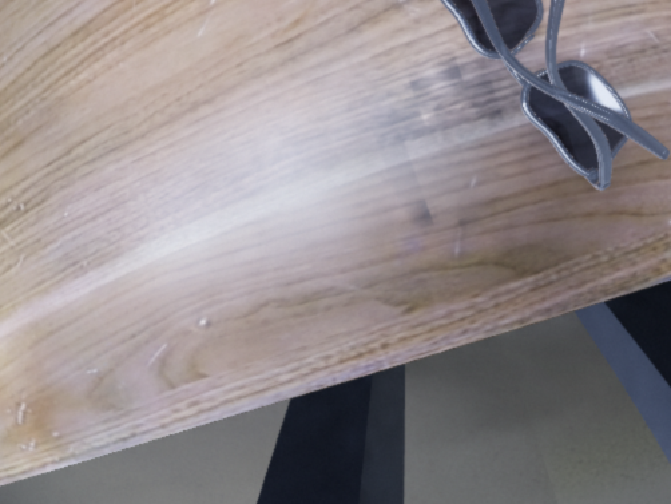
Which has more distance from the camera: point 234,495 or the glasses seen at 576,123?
point 234,495
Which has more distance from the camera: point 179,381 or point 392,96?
point 179,381
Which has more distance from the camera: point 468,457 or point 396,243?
point 468,457
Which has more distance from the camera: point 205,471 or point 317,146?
point 205,471
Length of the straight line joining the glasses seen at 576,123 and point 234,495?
approx. 144.8 centimetres
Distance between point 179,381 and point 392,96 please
approx. 20.9 centimetres
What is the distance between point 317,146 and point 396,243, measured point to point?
approx. 6.6 centimetres
